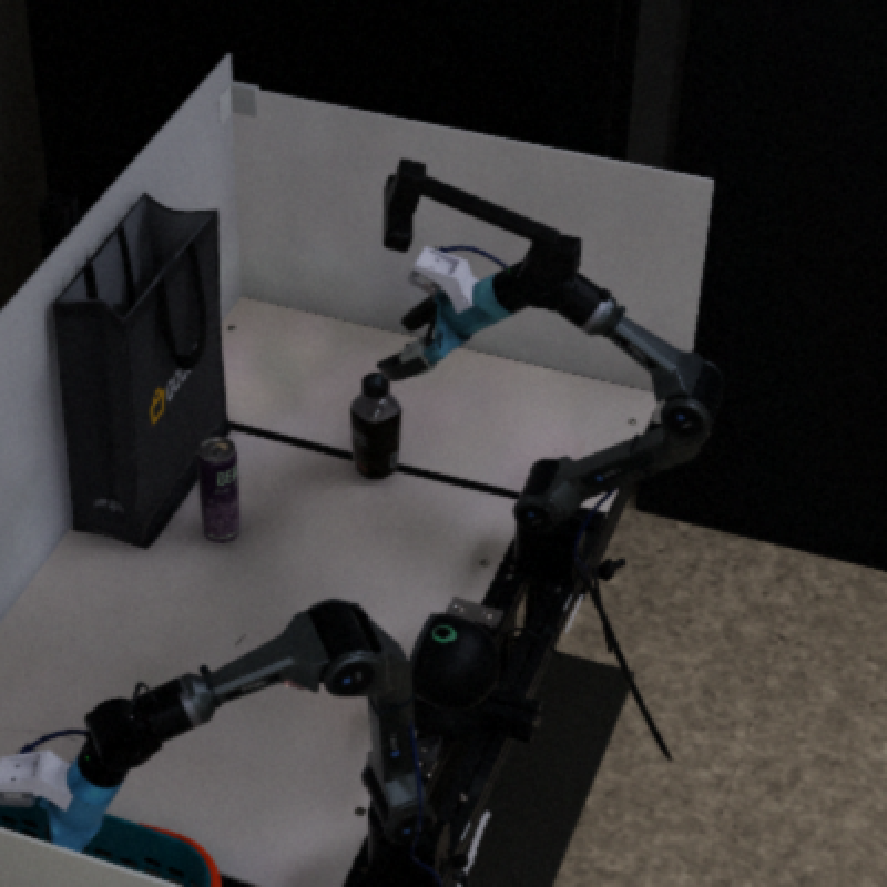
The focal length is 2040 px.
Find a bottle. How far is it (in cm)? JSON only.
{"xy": [366, 431], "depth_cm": 292.7}
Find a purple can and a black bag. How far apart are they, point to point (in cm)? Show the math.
Purple can: at (218, 484), depth ≈ 282.0 cm
Black bag: at (156, 344), depth ≈ 275.8 cm
Offset in the image plane ≈ 20.7 cm
Depth offset = 282.0 - 275.8 = 6.2 cm
Total distance = √(offset in the image plane² + depth offset²) = √(20.7² + 6.2²) = 21.6 cm
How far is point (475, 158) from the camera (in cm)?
301.2
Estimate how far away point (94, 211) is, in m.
2.758
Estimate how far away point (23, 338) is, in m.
2.646
